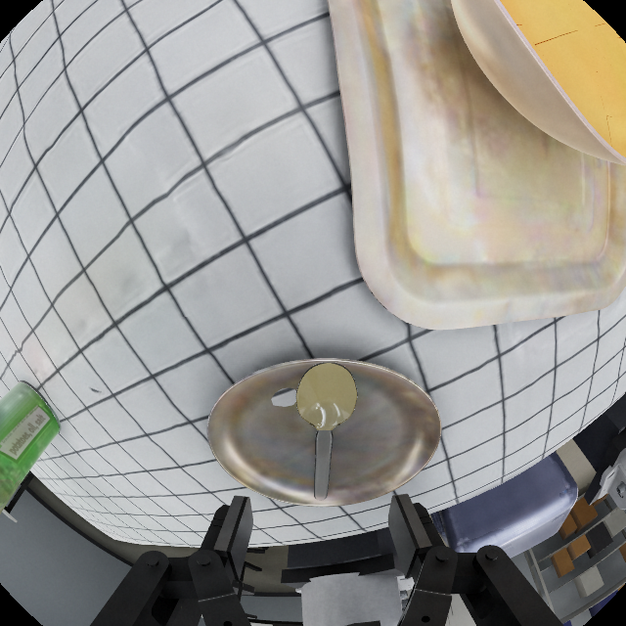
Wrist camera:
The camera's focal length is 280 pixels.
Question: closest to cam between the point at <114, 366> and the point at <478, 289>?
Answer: the point at <478, 289>

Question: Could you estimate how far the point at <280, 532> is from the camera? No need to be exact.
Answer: 23 centimetres

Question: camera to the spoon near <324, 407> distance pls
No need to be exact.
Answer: 15 centimetres

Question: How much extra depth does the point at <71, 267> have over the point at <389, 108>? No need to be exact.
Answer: 4 centimetres

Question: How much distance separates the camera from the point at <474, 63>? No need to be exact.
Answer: 8 centimetres

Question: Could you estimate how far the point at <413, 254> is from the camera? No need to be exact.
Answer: 11 centimetres

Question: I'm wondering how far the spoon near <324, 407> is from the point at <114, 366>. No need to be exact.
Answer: 13 centimetres

